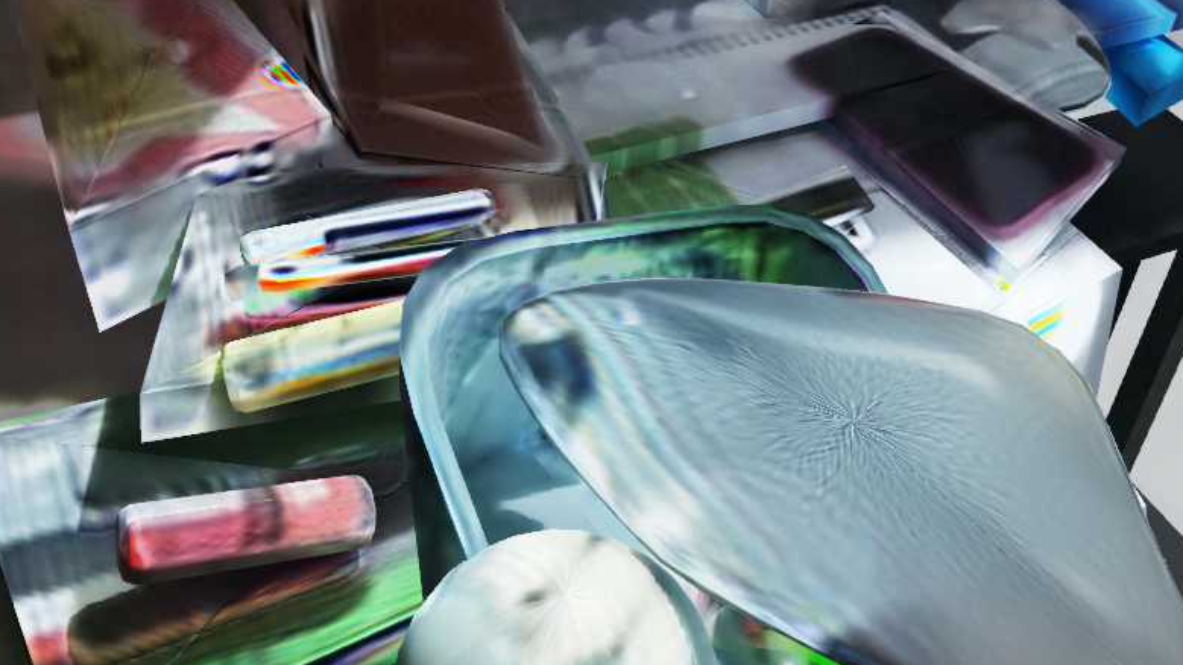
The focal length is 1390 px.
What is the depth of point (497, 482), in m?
0.328
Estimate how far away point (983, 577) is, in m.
0.237
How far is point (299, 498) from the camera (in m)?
0.397
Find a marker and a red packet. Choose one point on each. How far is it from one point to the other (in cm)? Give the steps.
Marker: at (296, 356), depth ≈ 40.9 cm
Red packet: at (140, 59), depth ≈ 47.0 cm
Gap across the image ≈ 11.7 cm
Depth gap = 47.0 - 40.9 = 6.1 cm
Straight-line distance = sqrt(gap across the image^2 + depth gap^2) = sqrt(11.7^2 + 6.1^2) = 13.2 cm
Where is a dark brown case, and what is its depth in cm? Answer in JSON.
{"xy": [448, 73], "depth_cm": 51.8}
